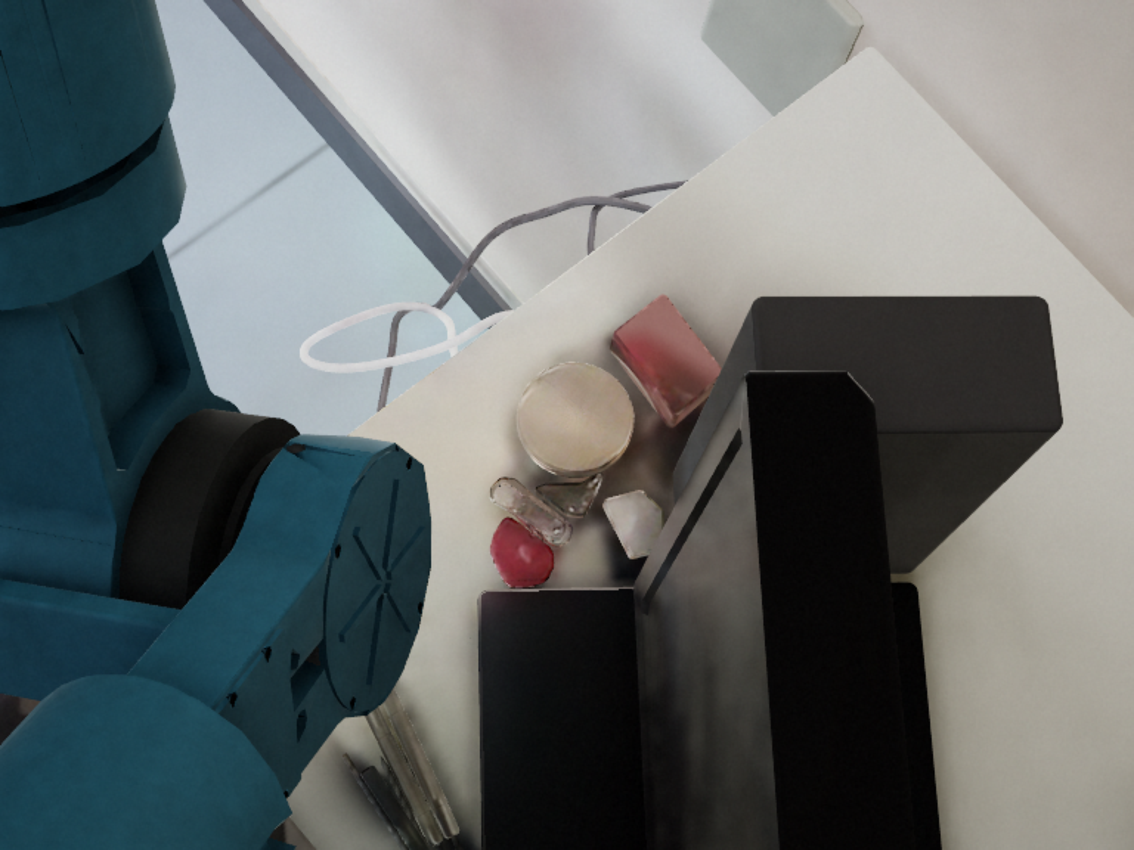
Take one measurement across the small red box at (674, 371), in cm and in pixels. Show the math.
True size ≈ 4.3 cm
Edges: (633, 317), (699, 404)
Size in the image = √((699 − 633)² + (404 − 317)²) = 109 px
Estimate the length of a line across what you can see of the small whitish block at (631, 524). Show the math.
True size ≈ 2.0 cm
Edges: (615, 533), (662, 509)
Size in the image = √((662 − 615)² + (533 − 509)²) = 53 px
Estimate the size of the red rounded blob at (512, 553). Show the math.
True size ≈ 2.7 cm
Edges: (492, 537), (547, 581)
Size in the image = √((547 − 492)² + (581 − 537)²) = 70 px
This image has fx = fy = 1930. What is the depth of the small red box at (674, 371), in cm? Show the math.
Distance from the camera = focal length × true size ÷ size in the image = 1930 × 4.3 ÷ 109 = 76.1 cm
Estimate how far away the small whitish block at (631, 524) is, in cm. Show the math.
Distance from the camera = focal length × true size ÷ size in the image = 1930 × 2.0 ÷ 53 = 72.8 cm
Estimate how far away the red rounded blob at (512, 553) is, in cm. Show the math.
Distance from the camera = focal length × true size ÷ size in the image = 1930 × 2.7 ÷ 70 = 74.4 cm
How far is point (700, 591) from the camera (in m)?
0.595
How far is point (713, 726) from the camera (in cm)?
57.2
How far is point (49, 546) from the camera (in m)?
0.488
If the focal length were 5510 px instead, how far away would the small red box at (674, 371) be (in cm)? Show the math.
Distance from the camera = focal length × true size ÷ size in the image = 5510 × 4.3 ÷ 109 = 217.4 cm
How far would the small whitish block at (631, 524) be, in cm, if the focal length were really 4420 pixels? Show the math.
Distance from the camera = focal length × true size ÷ size in the image = 4420 × 2.0 ÷ 53 = 166.8 cm
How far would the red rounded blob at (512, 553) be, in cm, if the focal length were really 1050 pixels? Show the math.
Distance from the camera = focal length × true size ÷ size in the image = 1050 × 2.7 ÷ 70 = 40.5 cm
